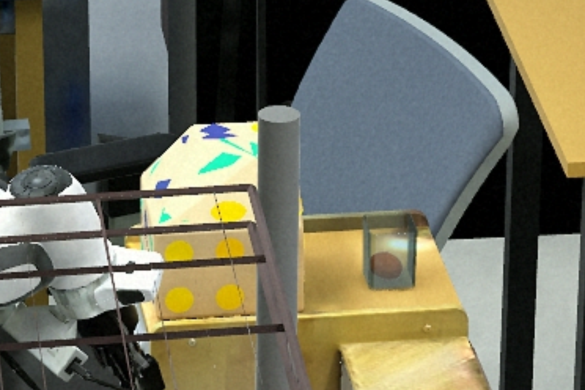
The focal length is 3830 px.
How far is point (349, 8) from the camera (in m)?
5.75
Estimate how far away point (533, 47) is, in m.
5.56
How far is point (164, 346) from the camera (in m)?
4.55
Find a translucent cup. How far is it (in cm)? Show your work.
Location: (400, 261)
Opposite edges: (390, 212), (390, 289)
Apparent size = 289 - 212 = 77 px
Actual size ≈ 9.7 cm
Depth = focal length * actual size / apparent size = 3830 * 9.7 / 77 = 482.5 cm
